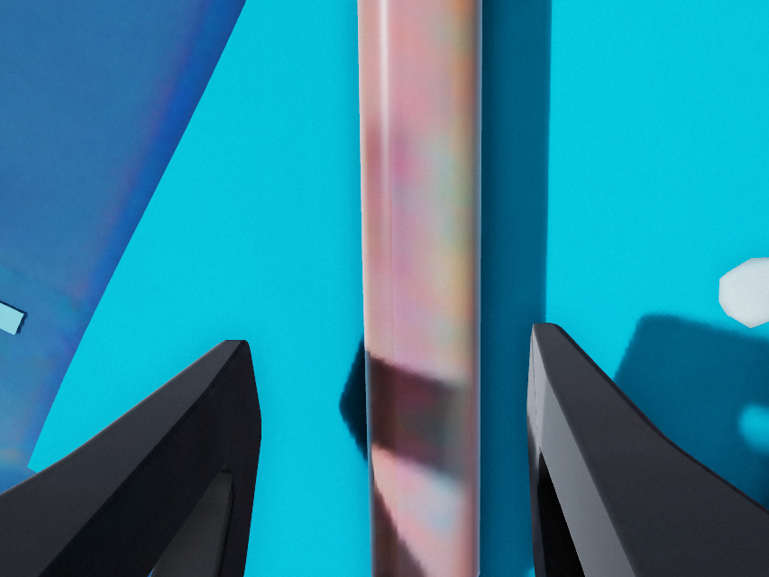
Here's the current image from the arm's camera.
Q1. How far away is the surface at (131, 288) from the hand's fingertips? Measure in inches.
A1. 1.6 in

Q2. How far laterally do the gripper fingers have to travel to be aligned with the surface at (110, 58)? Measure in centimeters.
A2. Left: 3.7 cm

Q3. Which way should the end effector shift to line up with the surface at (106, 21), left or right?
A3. Left

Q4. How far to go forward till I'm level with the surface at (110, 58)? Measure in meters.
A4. 0.032 m

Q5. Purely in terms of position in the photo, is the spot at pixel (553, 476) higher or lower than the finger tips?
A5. Lower

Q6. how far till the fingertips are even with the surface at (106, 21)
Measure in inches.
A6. 1.3 in

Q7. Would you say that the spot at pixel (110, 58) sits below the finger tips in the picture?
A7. No

